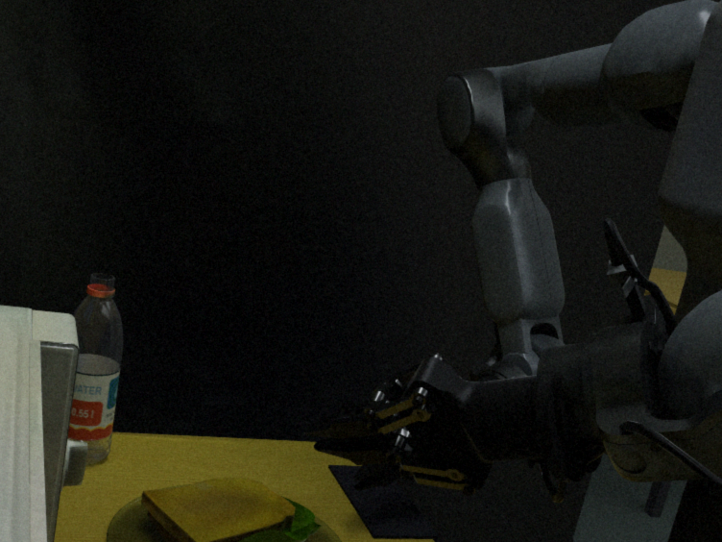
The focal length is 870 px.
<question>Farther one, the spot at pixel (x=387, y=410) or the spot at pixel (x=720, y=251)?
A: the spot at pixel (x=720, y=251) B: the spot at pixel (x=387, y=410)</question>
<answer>A</answer>
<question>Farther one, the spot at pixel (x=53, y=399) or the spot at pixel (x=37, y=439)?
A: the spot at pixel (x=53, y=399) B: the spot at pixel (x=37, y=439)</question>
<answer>A</answer>
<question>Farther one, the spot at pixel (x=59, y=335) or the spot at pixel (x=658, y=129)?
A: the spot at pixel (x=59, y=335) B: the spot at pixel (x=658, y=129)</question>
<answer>B</answer>
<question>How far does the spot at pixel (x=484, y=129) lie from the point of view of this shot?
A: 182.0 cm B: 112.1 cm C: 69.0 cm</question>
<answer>B</answer>
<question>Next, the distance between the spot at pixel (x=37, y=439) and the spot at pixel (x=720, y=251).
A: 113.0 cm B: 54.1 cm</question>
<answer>B</answer>
